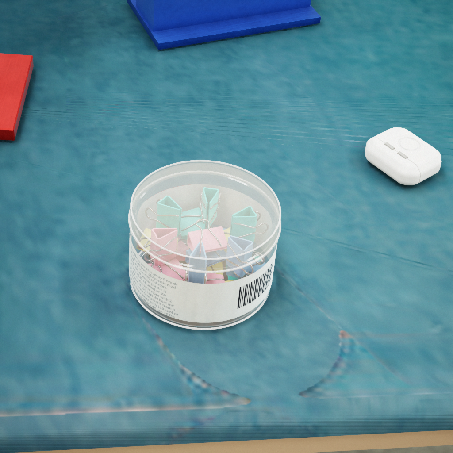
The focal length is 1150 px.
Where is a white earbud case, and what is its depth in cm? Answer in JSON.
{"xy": [405, 169], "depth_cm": 88.3}
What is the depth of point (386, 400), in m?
0.732
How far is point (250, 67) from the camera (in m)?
1.004
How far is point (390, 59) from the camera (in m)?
1.030
